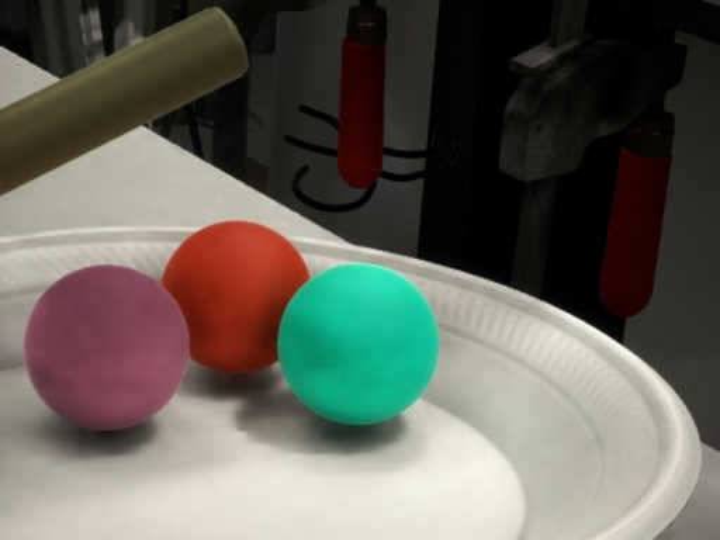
- the green ball at (355, 312) camera range: 0.493 m
- distance the point at (692, 485) to the mauve ball at (107, 369): 0.137 m
- the mauve ball at (107, 369) depth estimate: 0.479 m
- spatial distance the green ball at (355, 312) to the point at (356, 377): 0.015 m
- the point at (356, 377) distance from lens: 0.493 m
- farther object (the point at (480, 449) | the point at (41, 111)): The point at (480, 449)
- the point at (692, 485) camera depth: 0.443 m
- the point at (31, 454) depth from viewpoint: 0.485 m
